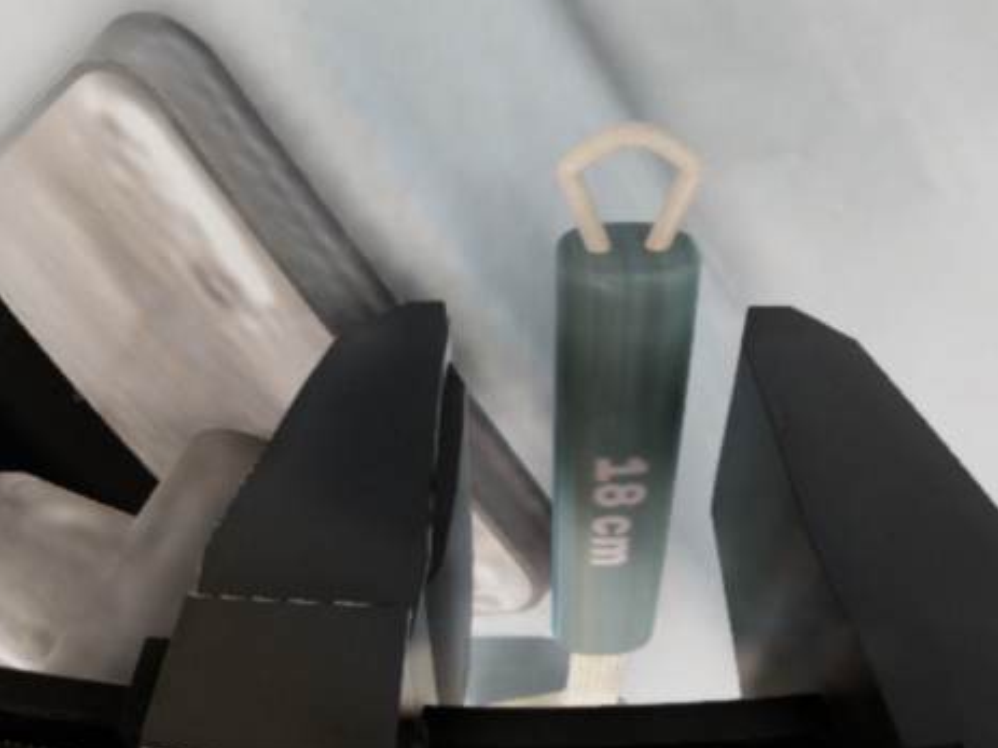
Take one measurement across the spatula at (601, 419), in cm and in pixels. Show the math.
Physical size ≈ 1.3 cm
Opposite edges: (554, 413), (683, 430)
Apparent size = sqrt((683 - 554)^2 + (430 - 413)^2) = 130 px
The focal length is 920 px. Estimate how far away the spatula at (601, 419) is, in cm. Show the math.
Depth = focal length * physical size / apparent size = 920 * 1.3 / 130 = 9.2 cm
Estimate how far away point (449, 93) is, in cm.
10.5
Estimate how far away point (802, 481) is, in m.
0.065
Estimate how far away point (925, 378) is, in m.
0.153
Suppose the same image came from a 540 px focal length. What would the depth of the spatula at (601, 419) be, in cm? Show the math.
Depth = focal length * physical size / apparent size = 540 * 1.3 / 130 = 5.4 cm
